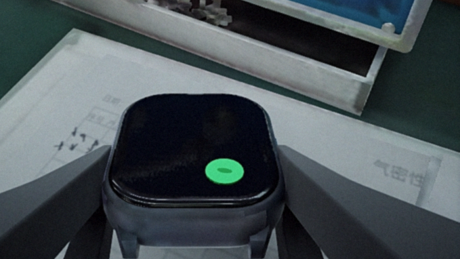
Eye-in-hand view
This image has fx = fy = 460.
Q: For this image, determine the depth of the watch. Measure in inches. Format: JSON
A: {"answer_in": 3.5}
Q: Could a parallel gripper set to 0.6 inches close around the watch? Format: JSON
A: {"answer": false}
